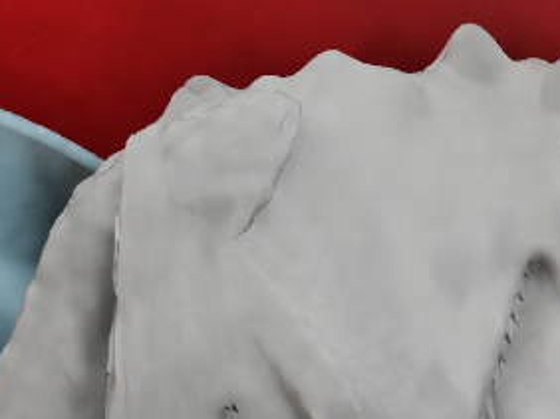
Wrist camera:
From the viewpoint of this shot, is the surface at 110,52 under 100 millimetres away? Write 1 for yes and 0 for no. 0
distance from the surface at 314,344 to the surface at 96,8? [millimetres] The distance is about 73 millimetres.
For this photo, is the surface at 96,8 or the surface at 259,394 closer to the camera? The surface at 259,394, it seems.
